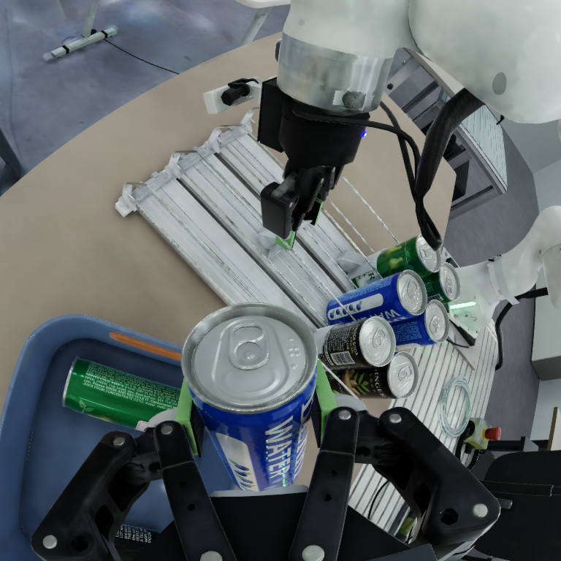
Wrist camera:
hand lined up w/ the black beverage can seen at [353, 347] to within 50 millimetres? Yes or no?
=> No.
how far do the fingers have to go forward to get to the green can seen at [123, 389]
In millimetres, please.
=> Around 88 millimetres to go.
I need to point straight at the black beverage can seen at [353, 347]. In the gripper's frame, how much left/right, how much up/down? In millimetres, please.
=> Move 101 millimetres right and 66 millimetres down.
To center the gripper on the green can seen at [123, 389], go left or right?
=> Looks like left.
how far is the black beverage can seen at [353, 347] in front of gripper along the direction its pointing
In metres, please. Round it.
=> Around 0.13 metres to go.
